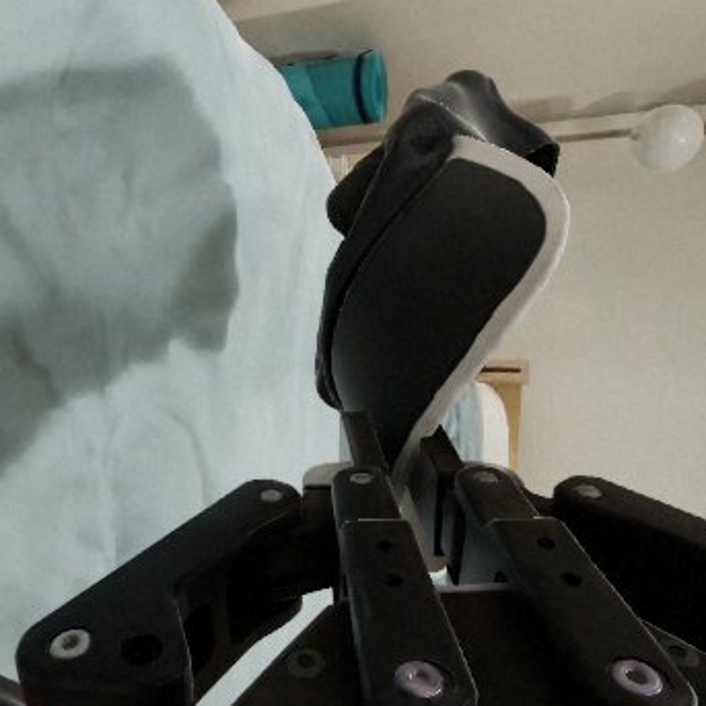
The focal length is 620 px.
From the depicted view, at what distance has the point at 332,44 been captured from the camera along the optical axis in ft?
6.098

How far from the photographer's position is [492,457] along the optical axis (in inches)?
56.03

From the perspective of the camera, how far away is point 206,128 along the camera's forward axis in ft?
1.289

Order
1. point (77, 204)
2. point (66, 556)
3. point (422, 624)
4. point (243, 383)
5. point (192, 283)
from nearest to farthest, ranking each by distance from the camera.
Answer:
point (422, 624)
point (66, 556)
point (77, 204)
point (192, 283)
point (243, 383)

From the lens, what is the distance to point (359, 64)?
1701mm

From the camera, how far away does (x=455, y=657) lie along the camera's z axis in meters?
0.073

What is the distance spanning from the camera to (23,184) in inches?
11.30

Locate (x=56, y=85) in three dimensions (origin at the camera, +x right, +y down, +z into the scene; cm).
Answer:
(-14.7, -13.2, 30.5)

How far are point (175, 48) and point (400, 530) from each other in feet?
1.124

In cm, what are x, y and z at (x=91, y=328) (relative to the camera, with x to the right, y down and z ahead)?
(-14.3, -1.3, 32.7)

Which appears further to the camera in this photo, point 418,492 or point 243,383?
point 243,383

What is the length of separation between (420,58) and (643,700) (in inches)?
80.69

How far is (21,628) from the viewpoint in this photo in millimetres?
269

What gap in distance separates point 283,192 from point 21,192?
0.866 ft

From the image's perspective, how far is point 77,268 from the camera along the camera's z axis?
12.44 inches

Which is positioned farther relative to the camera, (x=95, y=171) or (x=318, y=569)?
(x=95, y=171)

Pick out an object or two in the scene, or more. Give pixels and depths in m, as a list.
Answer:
- light fixture [663,138]: 1.657 m

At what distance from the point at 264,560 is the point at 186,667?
0.131 feet
